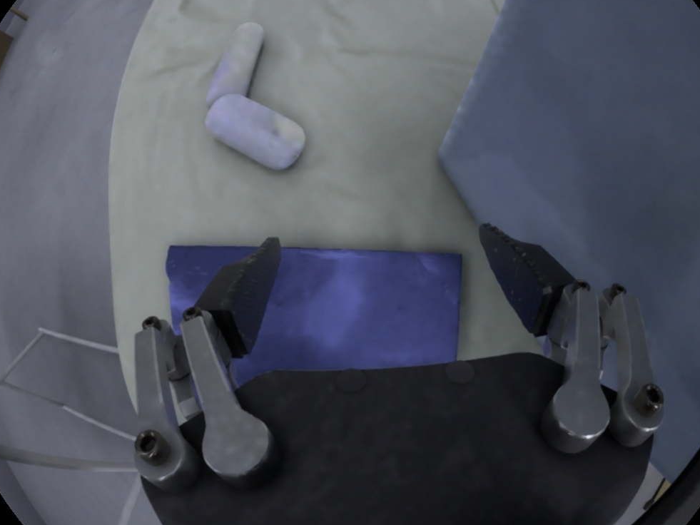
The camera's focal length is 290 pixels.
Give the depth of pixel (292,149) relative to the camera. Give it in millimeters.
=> Roughly 228 mm from the viewpoint.
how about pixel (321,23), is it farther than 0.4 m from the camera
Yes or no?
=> no
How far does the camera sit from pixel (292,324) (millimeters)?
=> That's 237 mm.
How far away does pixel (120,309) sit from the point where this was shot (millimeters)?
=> It's roughly 276 mm from the lens.
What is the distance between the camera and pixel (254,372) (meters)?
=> Approximately 0.240 m.
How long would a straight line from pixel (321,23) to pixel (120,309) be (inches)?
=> Roughly 15.9 in in a straight line.
